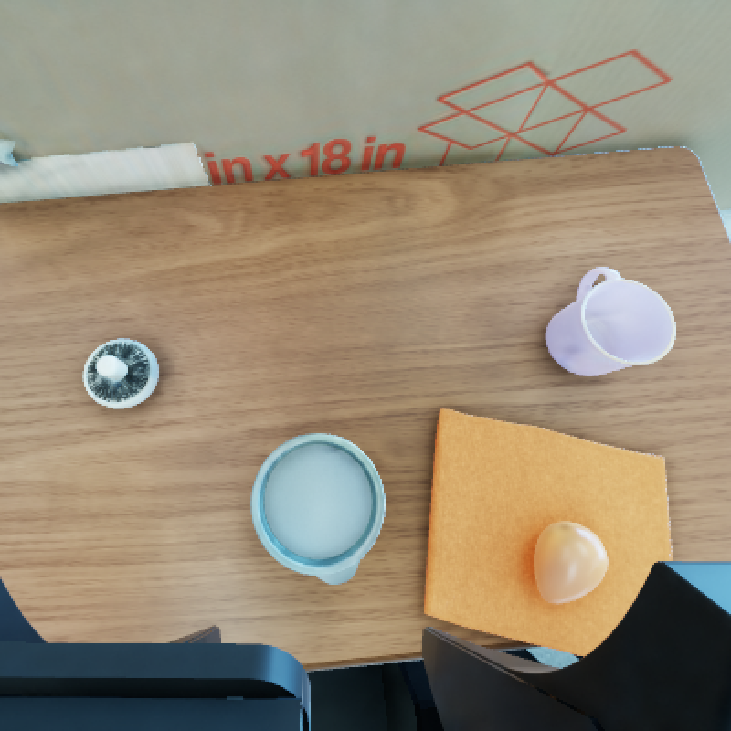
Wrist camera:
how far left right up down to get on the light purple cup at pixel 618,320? I'd say 19.7 centimeters right and 9.9 centimeters up.
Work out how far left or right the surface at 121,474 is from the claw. Estimate: 12.9 centimeters left.
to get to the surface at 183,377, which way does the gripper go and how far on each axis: Should be 9.5 centimeters left, 6.0 centimeters up and 13.6 centimeters forward.
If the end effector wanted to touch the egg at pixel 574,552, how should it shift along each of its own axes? The fingertips will meet the egg at pixel 574,552 after a gripper-frame move of 13.1 centimeters right, 1.1 centimeters down and 5.7 centimeters forward.
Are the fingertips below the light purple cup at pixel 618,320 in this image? Yes.
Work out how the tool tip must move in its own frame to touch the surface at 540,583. The fingertips will meet the surface at 540,583 after a gripper-frame move of 11.9 centimeters right, 3.5 centimeters down and 6.1 centimeters forward.
